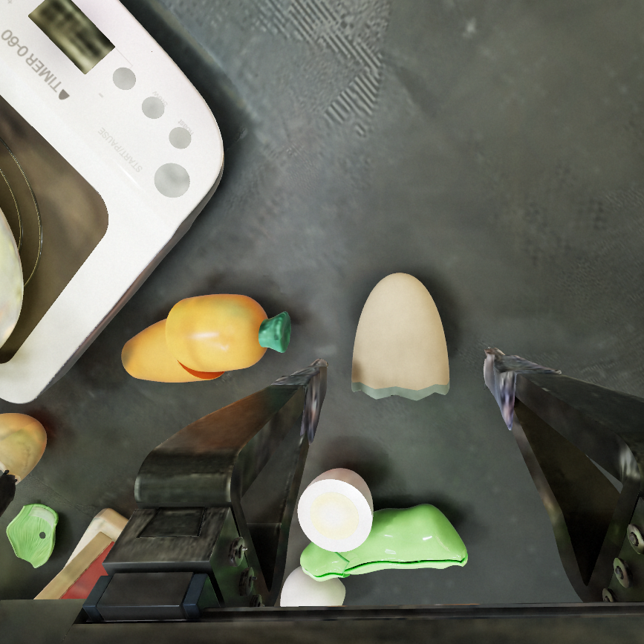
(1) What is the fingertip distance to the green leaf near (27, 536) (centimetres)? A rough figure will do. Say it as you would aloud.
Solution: thirty-two centimetres
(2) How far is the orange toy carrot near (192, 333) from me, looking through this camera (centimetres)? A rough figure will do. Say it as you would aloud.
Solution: sixteen centimetres
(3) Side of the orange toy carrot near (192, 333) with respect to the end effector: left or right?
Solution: left
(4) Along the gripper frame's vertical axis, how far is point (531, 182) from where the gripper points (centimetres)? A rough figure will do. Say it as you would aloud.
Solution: up: six centimetres
